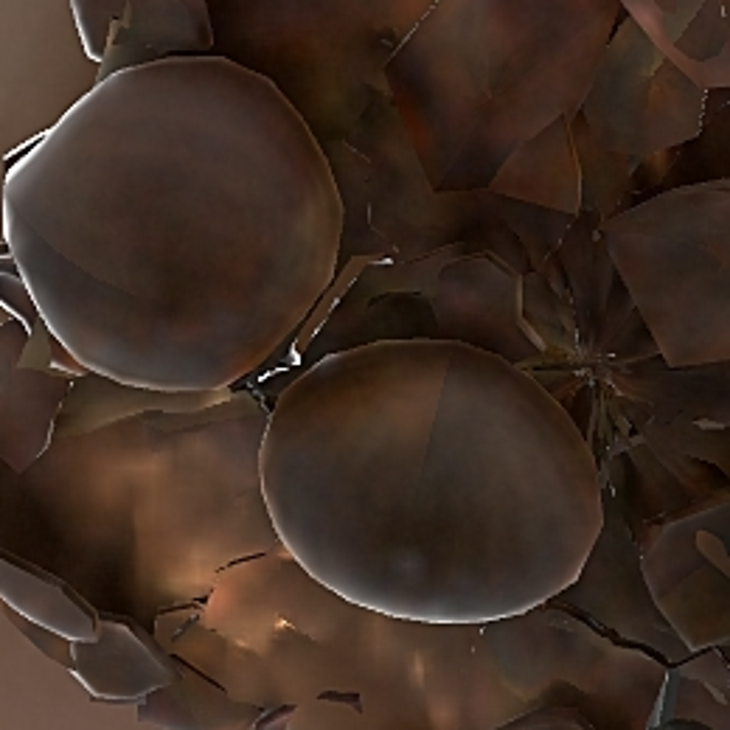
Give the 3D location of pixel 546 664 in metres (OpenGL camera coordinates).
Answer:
(0.017, -0.029, -0.142)

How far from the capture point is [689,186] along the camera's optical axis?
4.38 inches

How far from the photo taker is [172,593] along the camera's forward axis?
150 mm

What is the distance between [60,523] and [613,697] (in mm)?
58

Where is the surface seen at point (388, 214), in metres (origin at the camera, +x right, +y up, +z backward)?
(0.002, 0.013, -0.121)

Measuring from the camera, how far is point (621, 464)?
13.1 centimetres

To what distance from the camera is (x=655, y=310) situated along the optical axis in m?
0.117

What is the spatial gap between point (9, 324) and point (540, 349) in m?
0.051

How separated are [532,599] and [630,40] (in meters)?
0.046

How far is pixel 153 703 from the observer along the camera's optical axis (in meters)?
0.154

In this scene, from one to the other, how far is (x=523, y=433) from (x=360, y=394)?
0.53 inches

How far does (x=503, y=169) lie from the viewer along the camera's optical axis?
114mm

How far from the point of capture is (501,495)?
0.114m

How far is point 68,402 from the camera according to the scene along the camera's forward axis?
13.9cm

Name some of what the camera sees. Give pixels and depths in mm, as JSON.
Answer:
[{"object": "brown chestnut", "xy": [414, 512], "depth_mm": 114}, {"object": "dark brown flake", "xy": [672, 262], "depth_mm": 117}]
